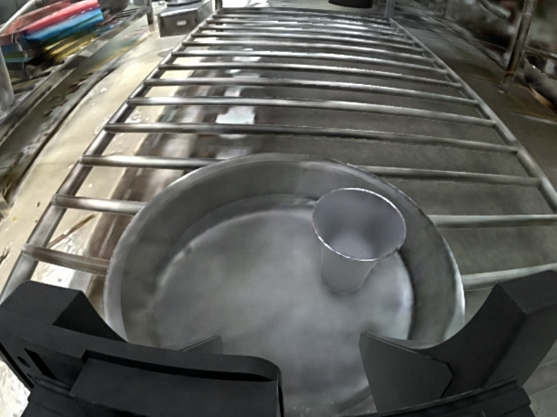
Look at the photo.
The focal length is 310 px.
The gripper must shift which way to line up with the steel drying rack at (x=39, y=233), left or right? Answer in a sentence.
I'd say left.
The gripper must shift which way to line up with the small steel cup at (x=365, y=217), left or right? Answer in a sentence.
I'd say right.
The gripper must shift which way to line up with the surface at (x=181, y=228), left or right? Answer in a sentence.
I'd say left.
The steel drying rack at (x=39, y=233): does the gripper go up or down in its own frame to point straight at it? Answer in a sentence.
Move down.
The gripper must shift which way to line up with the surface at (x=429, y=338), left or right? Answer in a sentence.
I'd say right.
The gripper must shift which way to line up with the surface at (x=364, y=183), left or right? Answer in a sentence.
I'd say right.
